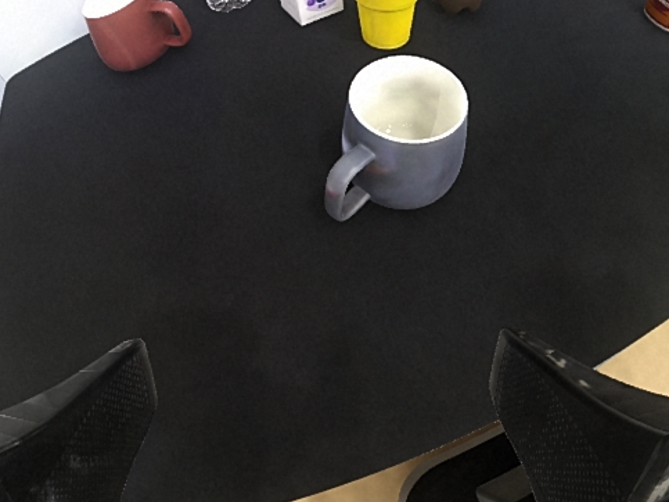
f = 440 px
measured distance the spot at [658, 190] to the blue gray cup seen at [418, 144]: 26.3 centimetres.
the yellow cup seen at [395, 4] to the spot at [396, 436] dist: 35.8 centimetres.
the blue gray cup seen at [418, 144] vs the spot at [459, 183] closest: The blue gray cup seen at [418, 144].
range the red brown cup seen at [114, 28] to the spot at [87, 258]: 23.8 centimetres.
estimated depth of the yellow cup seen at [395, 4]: 35.4 centimetres.
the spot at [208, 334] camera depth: 30.7 centimetres.
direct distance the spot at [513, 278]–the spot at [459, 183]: 8.9 centimetres.
